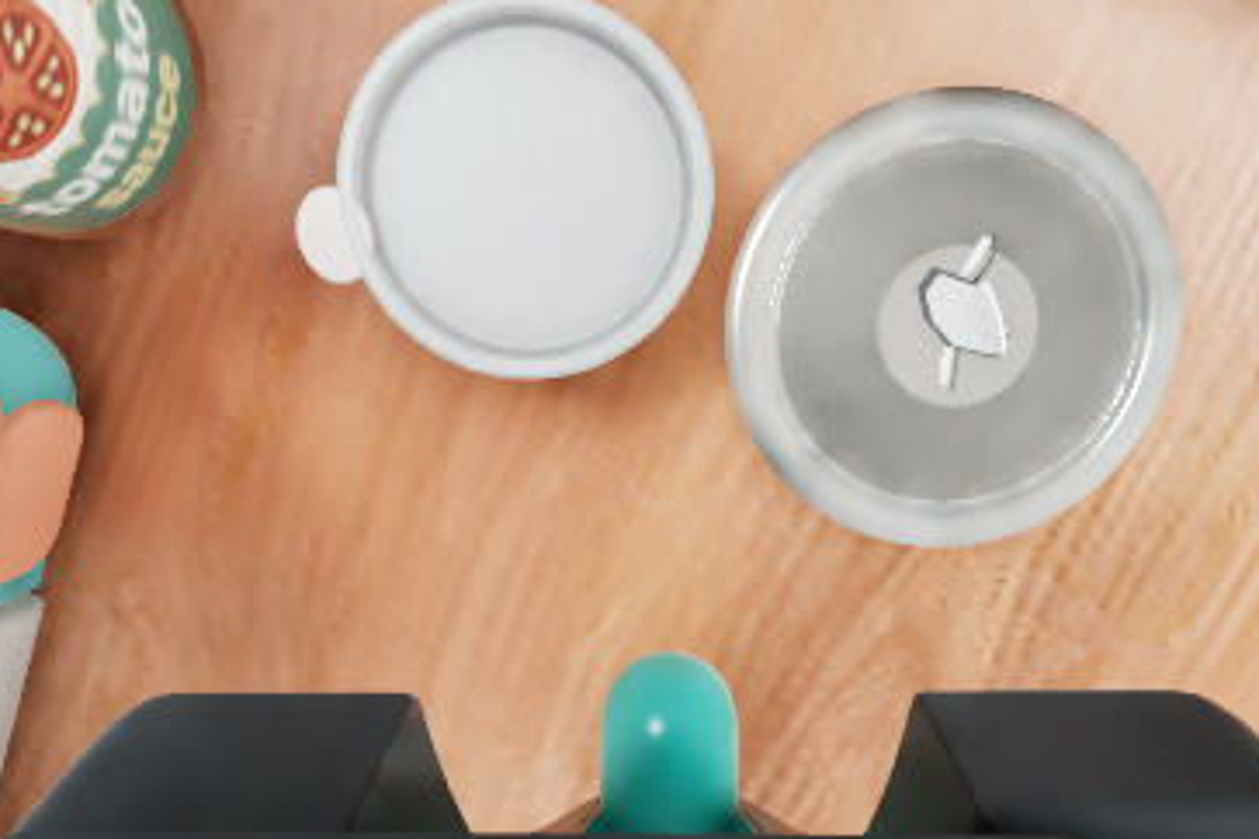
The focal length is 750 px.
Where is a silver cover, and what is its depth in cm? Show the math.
Location: (1031, 310)
Opposite edges: (953, 87), (953, 546)
Size in the image = 546 - 87 = 459 px
Real size ≈ 10.2 cm
Distance = focal length * real size / size in the image = 750 * 10.2 / 459 = 16.7 cm
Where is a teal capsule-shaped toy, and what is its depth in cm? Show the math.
Location: (660, 740)
Opposite edges: (600, 743), (737, 743)
Size in the image = 737 - 600 = 137 px
Real size ≈ 2.4 cm
Distance = focal length * real size / size in the image = 750 * 2.4 / 137 = 13.1 cm
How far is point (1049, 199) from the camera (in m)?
0.16
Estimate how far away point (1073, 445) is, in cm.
17.2
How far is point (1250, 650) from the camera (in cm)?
18.2
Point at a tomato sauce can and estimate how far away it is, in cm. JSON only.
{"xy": [60, 36], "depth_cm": 12.3}
